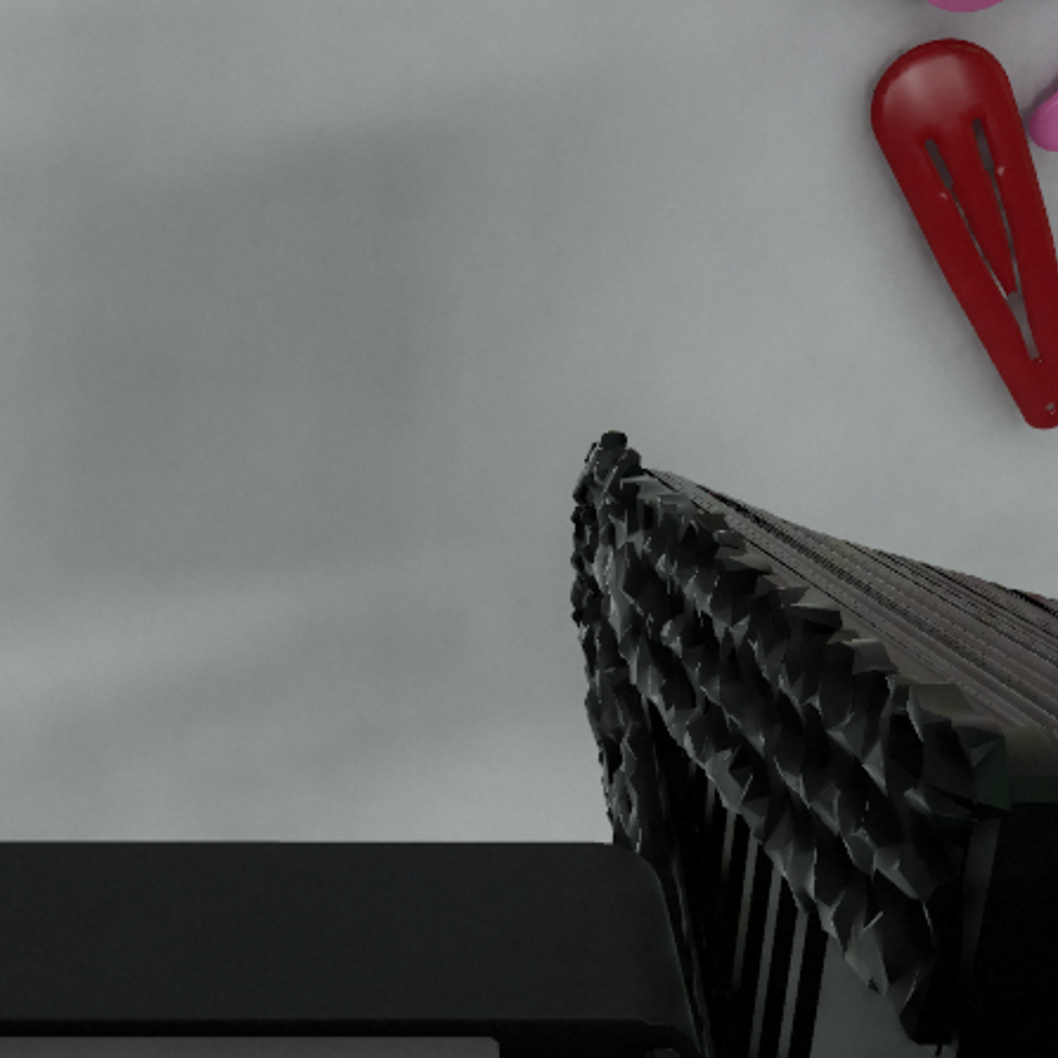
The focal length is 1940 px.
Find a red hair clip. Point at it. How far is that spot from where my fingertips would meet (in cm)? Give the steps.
Where the fingertips would meet: pixel (224, 537), depth ~ 14.8 cm
Red hair clip: pixel (910, 102), depth ~ 18.4 cm
Ahead = object depth - fingertip depth = 18.4 - 14.8 = 3.6 cm
Right of the fingertips ~ 6.3 cm
Down from the fingertips ~ -3.8 cm
Straight-line distance = sqrt(ahead**2 + right**2 + down**2) = sqrt(3.6**2 + 6.3**2 + (-3.8)**2) = 8.2 cm
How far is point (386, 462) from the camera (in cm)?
20.3
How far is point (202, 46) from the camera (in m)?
0.183
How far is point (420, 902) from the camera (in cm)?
6.2
